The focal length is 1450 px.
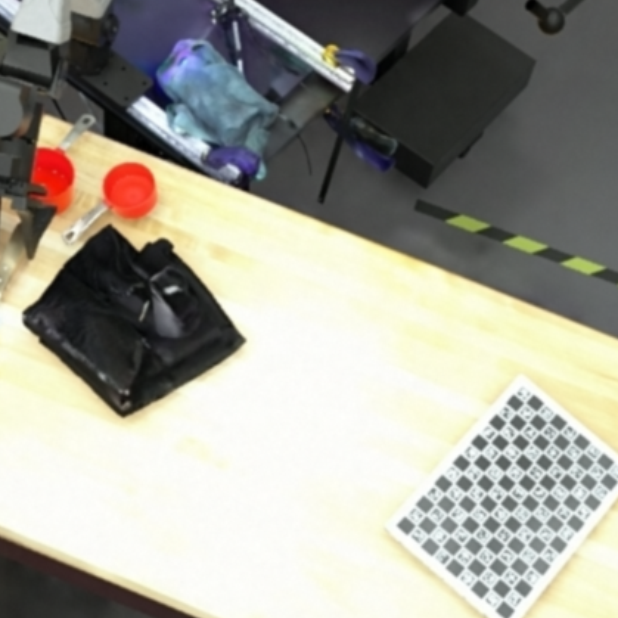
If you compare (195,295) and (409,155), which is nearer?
(195,295)

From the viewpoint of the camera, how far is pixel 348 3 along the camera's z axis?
93.00 inches

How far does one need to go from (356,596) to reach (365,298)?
1.434ft

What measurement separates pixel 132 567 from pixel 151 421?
20.2 cm

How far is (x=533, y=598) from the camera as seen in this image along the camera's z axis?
1780mm

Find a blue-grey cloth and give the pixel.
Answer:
(244,120)

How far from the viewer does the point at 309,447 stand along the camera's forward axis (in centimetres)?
187.3

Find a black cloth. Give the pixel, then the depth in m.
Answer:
(158, 328), 1.891 m

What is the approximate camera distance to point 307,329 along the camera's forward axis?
196.7 cm

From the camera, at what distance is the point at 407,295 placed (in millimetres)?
2018

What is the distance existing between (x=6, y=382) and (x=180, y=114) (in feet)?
1.632

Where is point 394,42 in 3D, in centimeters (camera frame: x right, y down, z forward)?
(13.6, -42.4, 233.1)

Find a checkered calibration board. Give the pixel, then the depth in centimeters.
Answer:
(471,536), 180.7 centimeters

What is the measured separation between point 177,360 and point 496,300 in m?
0.465

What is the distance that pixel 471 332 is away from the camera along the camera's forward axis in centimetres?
200.0

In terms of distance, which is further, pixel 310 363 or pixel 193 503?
pixel 310 363

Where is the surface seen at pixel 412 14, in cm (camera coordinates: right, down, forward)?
(16.7, -47.5, 236.7)

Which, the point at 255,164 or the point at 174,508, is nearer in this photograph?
the point at 174,508

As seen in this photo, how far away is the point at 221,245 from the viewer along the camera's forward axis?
202.1 cm

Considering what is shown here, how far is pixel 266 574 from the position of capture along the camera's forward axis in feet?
5.811
